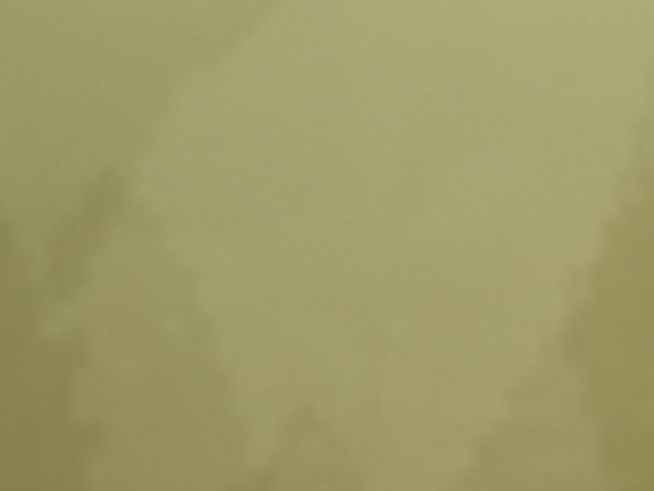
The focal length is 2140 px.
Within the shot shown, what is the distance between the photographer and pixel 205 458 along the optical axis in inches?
7.36

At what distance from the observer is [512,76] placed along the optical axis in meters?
0.202

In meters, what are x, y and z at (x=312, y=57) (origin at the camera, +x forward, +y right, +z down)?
(0.205, -0.001, -0.018)

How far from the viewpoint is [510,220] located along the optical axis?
195mm

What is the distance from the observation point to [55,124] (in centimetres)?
20.5

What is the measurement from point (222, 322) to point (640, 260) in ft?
0.124

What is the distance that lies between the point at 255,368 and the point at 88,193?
2.4cm

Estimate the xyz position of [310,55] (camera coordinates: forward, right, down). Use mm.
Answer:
(205, -2, -18)

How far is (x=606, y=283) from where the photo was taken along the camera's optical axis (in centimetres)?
19.1

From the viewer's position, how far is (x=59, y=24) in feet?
0.689

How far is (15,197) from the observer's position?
20.1 cm

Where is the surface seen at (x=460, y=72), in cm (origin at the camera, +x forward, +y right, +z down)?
(20.3, 1.3, -1.6)

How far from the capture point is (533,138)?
199mm

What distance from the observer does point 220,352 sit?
0.629 feet
